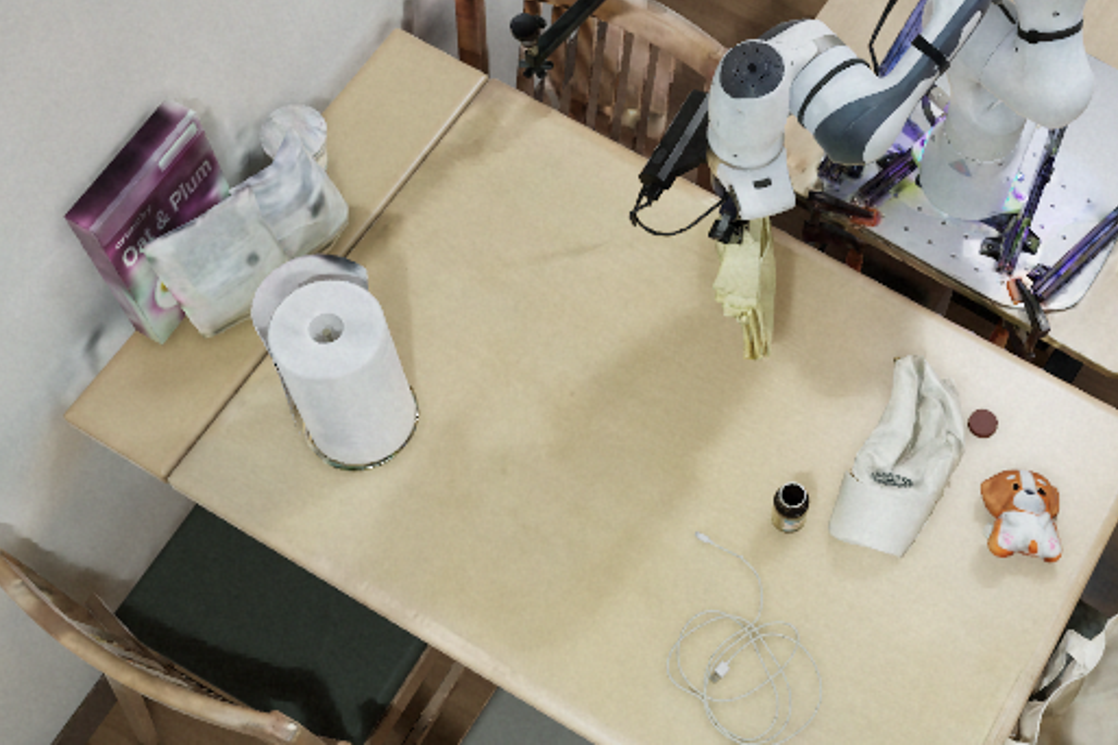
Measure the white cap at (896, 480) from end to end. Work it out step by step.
Real span ~ 25.7 cm
Edges: (868, 546), (940, 379)
Span in pixels = sqrt((940 - 868)**2 + (546 - 379)**2) = 182 px
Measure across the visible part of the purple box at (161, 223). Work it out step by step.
Real span ~ 21.4 cm
Edges: (108, 285), (217, 159)
Span in pixels = sqrt((217 - 108)**2 + (285 - 159)**2) = 167 px
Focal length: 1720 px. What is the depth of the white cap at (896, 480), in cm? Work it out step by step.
Distance from the camera = focal length * real span / span in pixels = 1720 * 25.7 / 182 = 242.9 cm
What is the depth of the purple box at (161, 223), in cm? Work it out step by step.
Distance from the camera = focal length * real span / span in pixels = 1720 * 21.4 / 167 = 220.4 cm
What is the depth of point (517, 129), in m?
2.568
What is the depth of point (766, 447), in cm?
235.6
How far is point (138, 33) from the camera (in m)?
2.084
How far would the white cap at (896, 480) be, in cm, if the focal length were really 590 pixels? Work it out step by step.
Distance from the camera = focal length * real span / span in pixels = 590 * 25.7 / 182 = 83.3 cm
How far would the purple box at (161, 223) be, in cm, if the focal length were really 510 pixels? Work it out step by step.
Distance from the camera = focal length * real span / span in pixels = 510 * 21.4 / 167 = 65.4 cm
